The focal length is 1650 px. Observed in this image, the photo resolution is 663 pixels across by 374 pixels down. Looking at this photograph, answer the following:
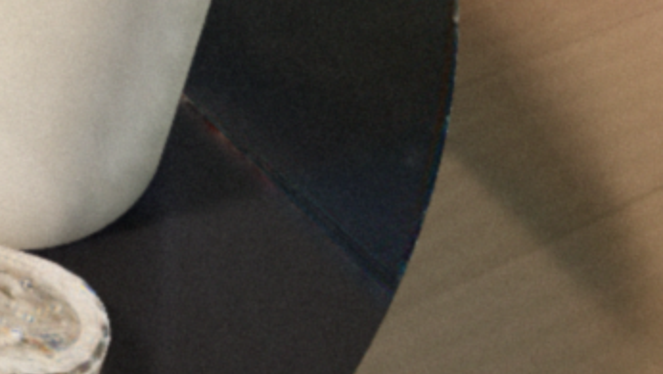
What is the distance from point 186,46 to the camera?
1.981 feet

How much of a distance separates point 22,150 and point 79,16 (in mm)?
89

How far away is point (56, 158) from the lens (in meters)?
0.62

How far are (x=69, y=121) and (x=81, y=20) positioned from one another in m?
0.07

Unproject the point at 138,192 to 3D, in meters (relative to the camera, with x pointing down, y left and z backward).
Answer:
(0.002, 0.080, -0.693)

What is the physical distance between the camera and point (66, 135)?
1.975 ft

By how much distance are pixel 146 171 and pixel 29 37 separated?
5.64 inches

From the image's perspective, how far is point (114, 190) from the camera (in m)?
0.66

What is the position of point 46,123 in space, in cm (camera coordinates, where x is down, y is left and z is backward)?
(-2.3, 10.1, -59.2)

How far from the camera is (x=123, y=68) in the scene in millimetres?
575

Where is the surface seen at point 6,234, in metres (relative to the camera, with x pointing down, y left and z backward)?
(0.019, 0.129, -0.665)

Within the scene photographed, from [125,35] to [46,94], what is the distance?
1.59 inches

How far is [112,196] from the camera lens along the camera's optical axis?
667 mm

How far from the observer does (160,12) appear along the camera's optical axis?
55.5cm

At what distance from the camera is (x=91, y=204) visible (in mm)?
661

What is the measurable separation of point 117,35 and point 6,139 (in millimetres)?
74

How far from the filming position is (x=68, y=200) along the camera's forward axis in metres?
0.65
